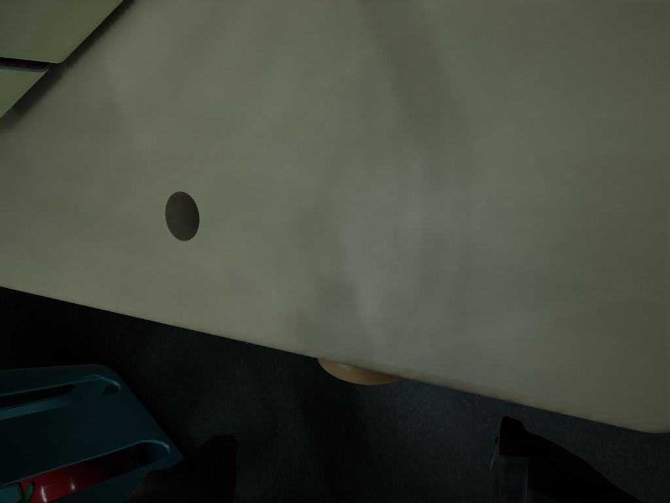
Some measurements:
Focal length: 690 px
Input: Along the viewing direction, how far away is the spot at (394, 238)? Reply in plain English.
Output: Depth: 8.4 centimeters.
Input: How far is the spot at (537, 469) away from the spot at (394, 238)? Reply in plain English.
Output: Somewhere around 5.3 centimeters.
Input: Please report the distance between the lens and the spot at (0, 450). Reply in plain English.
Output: About 22.3 centimeters.
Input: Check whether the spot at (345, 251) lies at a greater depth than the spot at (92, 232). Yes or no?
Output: no
